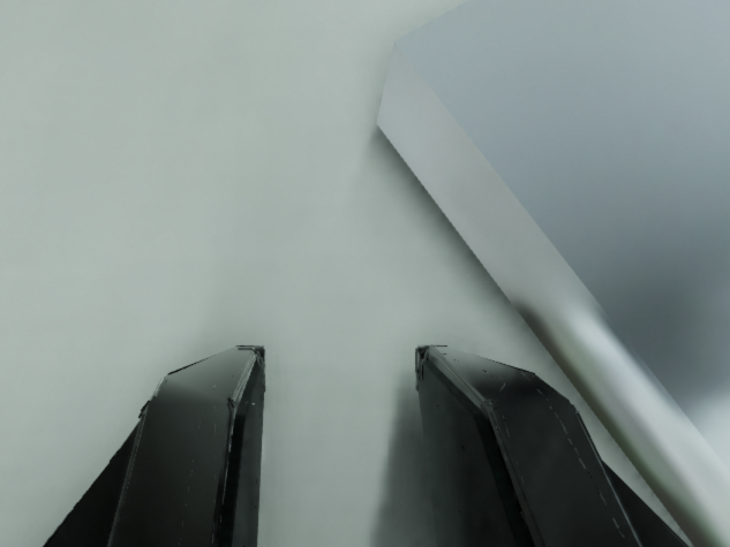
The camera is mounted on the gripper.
I'd like the distance from the camera to pixel (8,312). Round it. 11cm
Distance of pixel (303,351) from the lens? Round it. 11cm
Estimate the camera's range to pixel (205,397). Round it. 7cm
For this image, determine the depth of pixel (331,17). Round it. 13cm
How far off is pixel (337,342) from whoever took this picture? Round it. 11cm
How far off is pixel (336,180) from whoever took this picture? Round it. 12cm
what is distance of pixel (693,283) to the camera
Round it. 10cm
